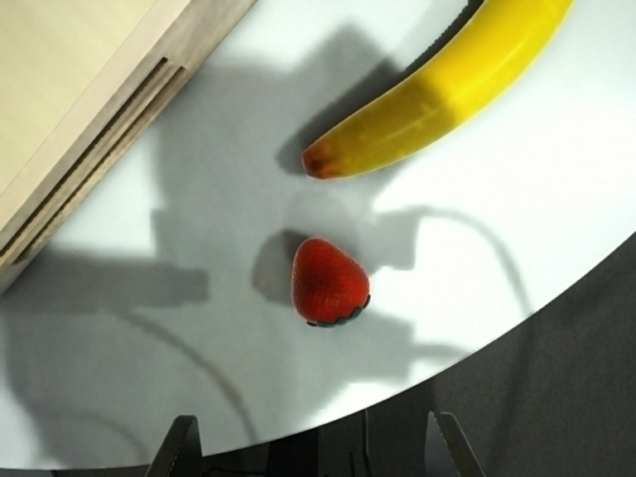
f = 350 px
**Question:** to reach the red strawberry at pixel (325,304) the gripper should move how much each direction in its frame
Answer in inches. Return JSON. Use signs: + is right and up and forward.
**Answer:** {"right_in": 0.2, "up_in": 0.4, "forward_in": 2.6}

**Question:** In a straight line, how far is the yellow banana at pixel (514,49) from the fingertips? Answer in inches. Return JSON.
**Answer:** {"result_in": 6.7}

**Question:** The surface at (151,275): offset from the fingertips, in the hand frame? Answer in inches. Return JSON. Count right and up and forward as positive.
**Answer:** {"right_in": -4.1, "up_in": 0.4, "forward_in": 4.3}

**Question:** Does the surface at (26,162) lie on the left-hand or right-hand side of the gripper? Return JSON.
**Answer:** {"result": "left"}

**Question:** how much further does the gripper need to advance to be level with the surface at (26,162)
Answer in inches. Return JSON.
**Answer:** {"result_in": 2.1}

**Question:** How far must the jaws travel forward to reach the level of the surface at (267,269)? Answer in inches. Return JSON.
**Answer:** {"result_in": 4.3}

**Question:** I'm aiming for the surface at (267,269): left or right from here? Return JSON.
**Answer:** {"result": "left"}

